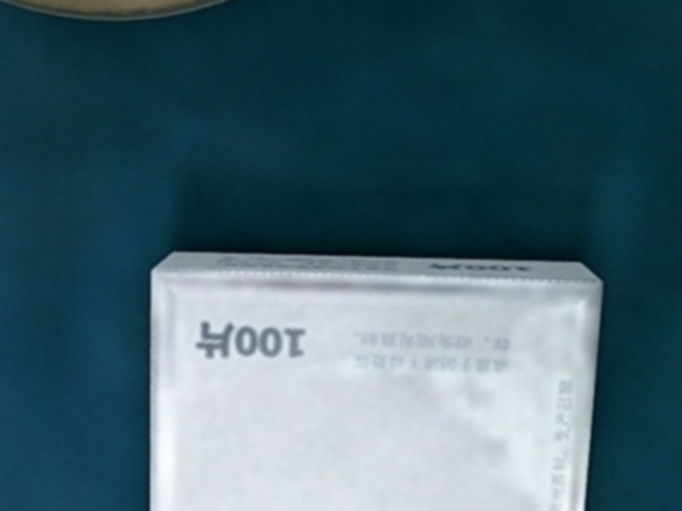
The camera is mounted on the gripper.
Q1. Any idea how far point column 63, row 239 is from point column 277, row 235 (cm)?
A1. 3.4 cm

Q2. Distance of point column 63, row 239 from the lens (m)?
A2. 0.189 m

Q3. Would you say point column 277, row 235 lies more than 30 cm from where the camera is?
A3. nope

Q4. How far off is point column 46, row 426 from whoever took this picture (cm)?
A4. 19.4 cm

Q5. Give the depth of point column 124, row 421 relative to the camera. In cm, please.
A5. 19.3 cm

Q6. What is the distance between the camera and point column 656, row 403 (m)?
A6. 0.190 m

